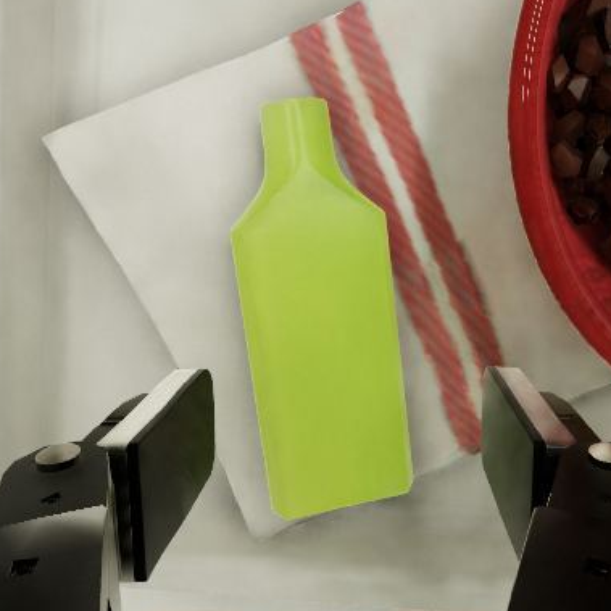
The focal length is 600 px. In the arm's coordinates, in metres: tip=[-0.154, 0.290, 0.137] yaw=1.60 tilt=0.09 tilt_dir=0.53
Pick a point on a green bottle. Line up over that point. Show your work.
Green bottle: pixel (360, 444)
Spot straight below the gripper: (348, 346)
Offset right in the picture ≈ 0.003 m
Offset up in the picture ≈ -0.028 m
Picture right, in the arm's axes = (cos(yaw), sin(yaw)) = (cos(1.60), sin(1.60)) = (-0.029, 1.000)
Picture up, in the arm's axes = (-sin(yaw), cos(yaw)) = (-1.000, -0.029)
Move = offset right × picture right + offset up × picture up = 0.003 × (-0.029, 1.000) + (-0.028) × (-1.000, -0.029) = (0.028, 0.004) m
Goal = tip + move = (-0.154, 0.290) + (0.028, 0.004) = (-0.126, 0.294) m
Length of the move = √(0.028² + 0.004²) = 0.028 m
Lined up before the move (within 0.02 m)? 0.028 ≥ 0.02, so no
